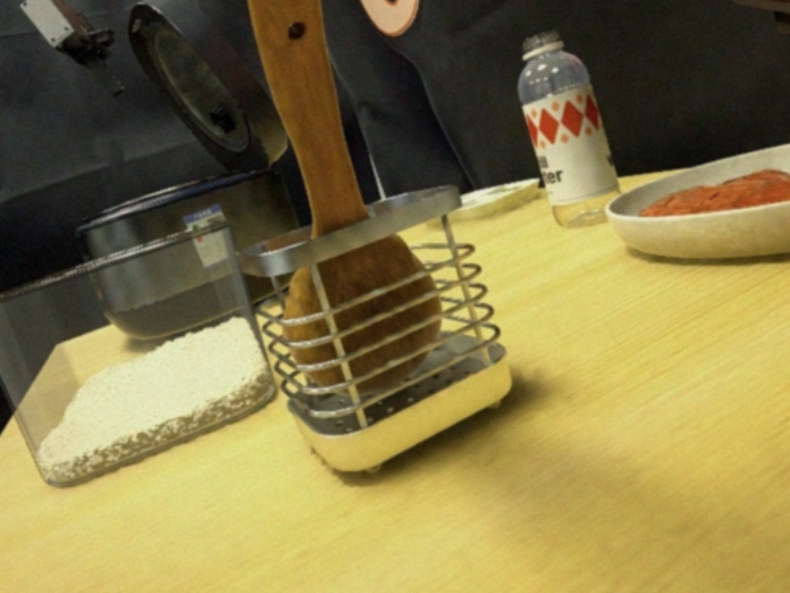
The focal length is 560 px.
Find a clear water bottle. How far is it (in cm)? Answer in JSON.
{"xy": [578, 159], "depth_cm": 54.0}
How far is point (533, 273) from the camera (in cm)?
45.2
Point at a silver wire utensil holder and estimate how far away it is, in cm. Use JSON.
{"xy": [477, 368], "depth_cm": 27.5}
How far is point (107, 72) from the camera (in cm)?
92.8
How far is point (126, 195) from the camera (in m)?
1.330
